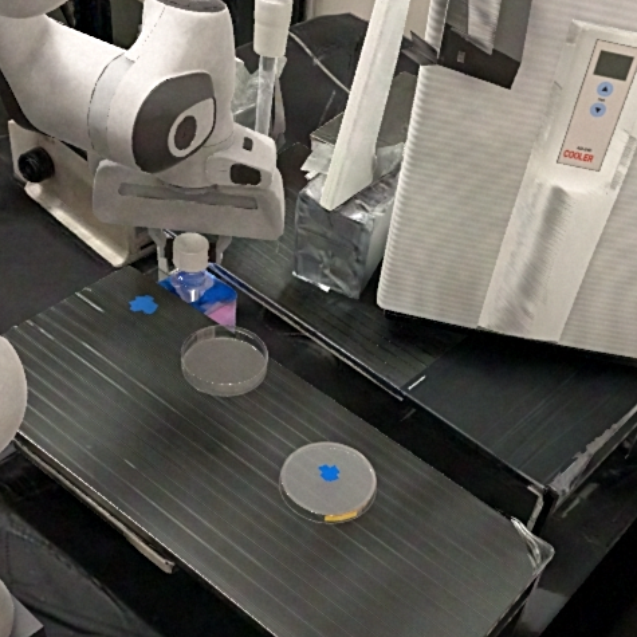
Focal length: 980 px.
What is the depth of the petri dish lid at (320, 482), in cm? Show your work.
True size ≈ 9.4 cm
Edge pixels: (279, 482), (376, 482)
Size in the image = 376 − 279 = 97 px
Distance = focal length × true size / size in the image = 980 × 9.4 / 97 = 95.0 cm
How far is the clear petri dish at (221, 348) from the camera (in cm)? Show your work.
True size ≈ 9.1 cm
Edge pixels: (181, 360), (268, 360)
Size in the image = 268 − 181 = 87 px
Distance = focal length × true size / size in the image = 980 × 9.1 / 87 = 102.5 cm
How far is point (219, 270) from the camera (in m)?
1.155
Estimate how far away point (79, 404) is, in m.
0.976
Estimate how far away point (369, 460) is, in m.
0.987
